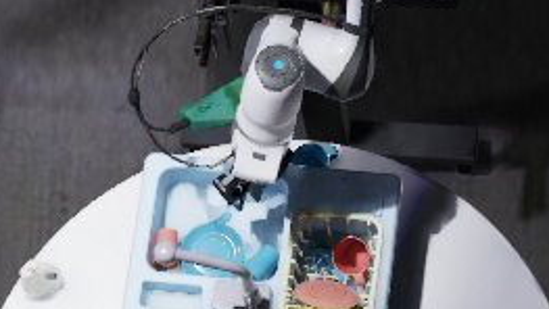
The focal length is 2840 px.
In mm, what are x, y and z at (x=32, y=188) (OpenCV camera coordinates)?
(-474, 67, 5559)

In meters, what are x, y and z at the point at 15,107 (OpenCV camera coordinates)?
(-0.513, -0.093, 5.629)

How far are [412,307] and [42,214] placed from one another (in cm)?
142.3

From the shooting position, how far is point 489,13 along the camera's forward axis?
18.366 feet

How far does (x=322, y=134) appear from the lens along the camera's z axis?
5.37 m

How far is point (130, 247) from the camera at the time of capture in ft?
14.31

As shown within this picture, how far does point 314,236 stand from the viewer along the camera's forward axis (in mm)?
4281

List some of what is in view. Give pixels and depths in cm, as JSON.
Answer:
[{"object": "bottle", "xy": [51, 278], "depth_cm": 431.4}, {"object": "orange plate", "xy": [309, 291], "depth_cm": 420.7}, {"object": "grey toy faucet", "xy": [245, 299], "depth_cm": 415.9}]

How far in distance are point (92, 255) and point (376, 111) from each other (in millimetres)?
1296

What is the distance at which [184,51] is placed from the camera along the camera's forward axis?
563.6 centimetres

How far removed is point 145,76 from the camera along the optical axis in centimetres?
562.5

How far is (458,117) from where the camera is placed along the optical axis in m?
5.52

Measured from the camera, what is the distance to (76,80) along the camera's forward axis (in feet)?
18.50

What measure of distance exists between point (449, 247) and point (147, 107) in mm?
1407
